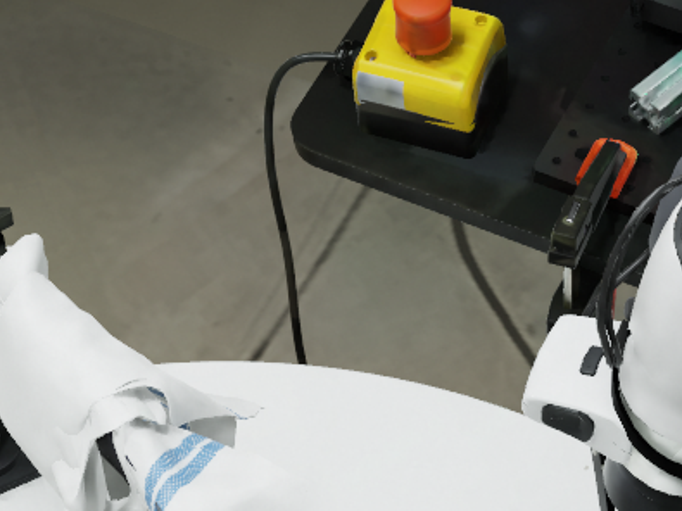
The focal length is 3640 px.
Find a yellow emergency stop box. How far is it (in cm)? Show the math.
Location: (449, 90)
Edges: (336, 51), (503, 93)
Span in the image = sqrt((503 - 336)^2 + (93 - 51)^2) = 172 px
Physical span ≈ 11.0 cm
Distance from the camera = focal length * physical span / span in the image = 3640 * 11.0 / 172 = 232.8 cm
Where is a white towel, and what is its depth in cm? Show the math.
Location: (92, 385)
Edges: (60, 498), (160, 369)
Span in the image = sqrt((160 - 60)^2 + (498 - 369)^2) = 163 px
Physical span ≈ 9.3 cm
Distance from the camera = focal length * physical span / span in the image = 3640 * 9.3 / 163 = 207.7 cm
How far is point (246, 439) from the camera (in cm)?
233.4
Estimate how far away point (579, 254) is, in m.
2.234
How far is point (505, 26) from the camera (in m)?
2.400
